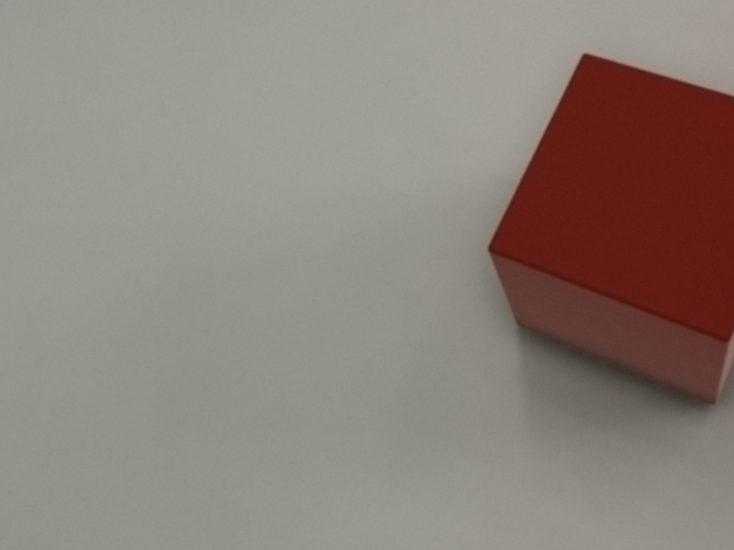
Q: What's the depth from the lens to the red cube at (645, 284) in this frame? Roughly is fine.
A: 0.19 m
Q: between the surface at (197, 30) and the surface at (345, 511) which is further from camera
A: The surface at (197, 30)
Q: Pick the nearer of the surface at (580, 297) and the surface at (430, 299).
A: The surface at (580, 297)
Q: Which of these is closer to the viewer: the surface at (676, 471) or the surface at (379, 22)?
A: The surface at (676, 471)
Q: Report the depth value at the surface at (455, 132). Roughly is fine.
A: 0.26 m
